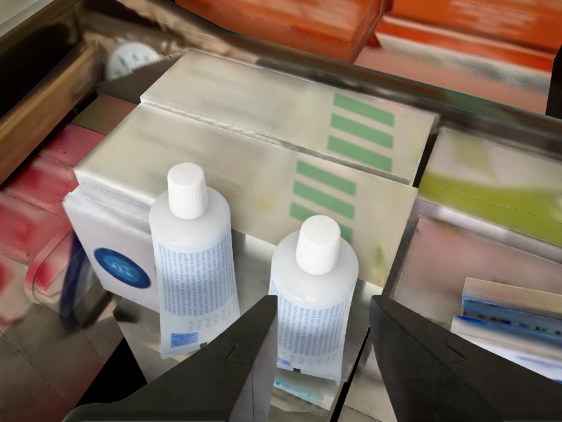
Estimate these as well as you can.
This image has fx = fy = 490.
The estimated depth of point (538, 94) from the camera is 43.7 cm.
The distance between the lens and the long brown block at pixel (39, 110) is 35.9 cm.
When point (34, 89) and point (403, 171) are compared by camera distance, the farther is point (34, 89).
The range from the camera to point (542, 385) is 8.9 cm.
Point (433, 43) is at a depth of 48.7 cm.
The depth of point (408, 158) is 28.7 cm.
Along the camera's viewing axis, point (355, 175) is 27.7 cm out.
